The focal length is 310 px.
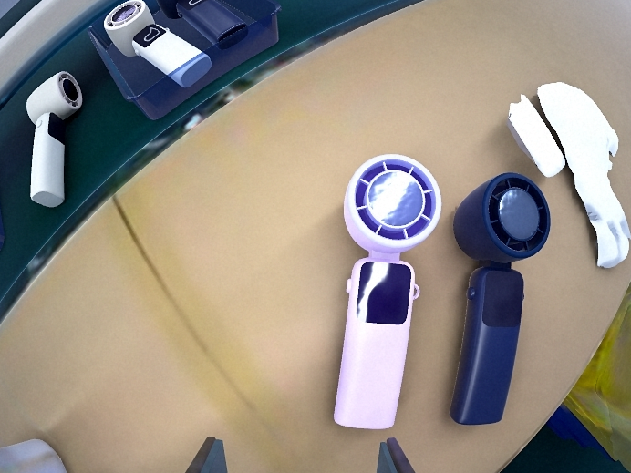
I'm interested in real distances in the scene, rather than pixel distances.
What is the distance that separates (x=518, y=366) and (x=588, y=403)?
49.6cm

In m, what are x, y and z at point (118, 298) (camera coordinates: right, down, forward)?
(-0.156, 0.049, 0.209)

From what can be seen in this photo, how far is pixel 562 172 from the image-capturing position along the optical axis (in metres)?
0.23

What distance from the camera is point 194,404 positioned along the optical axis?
187 mm

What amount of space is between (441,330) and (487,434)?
0.308 feet

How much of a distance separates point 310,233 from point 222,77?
7.27 inches

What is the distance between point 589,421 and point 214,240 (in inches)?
34.81

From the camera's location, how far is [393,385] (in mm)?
163

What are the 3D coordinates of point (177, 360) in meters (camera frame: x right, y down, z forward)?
(-0.099, 0.089, 0.196)

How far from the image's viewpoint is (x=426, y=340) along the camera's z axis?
0.20 metres

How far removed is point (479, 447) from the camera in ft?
0.56

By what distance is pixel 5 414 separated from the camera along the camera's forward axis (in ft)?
0.57

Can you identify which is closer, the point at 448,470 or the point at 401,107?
the point at 448,470

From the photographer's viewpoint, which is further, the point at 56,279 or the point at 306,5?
the point at 306,5

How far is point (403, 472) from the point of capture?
3.29 inches

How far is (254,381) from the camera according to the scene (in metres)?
0.19

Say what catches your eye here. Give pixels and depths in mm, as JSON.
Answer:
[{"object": "white fan", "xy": [46, 106], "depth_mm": 228}, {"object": "light purple handheld fan", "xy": [381, 188], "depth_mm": 164}, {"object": "dark blue handheld fan", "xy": [511, 206], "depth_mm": 159}]

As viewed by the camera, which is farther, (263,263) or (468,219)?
(263,263)
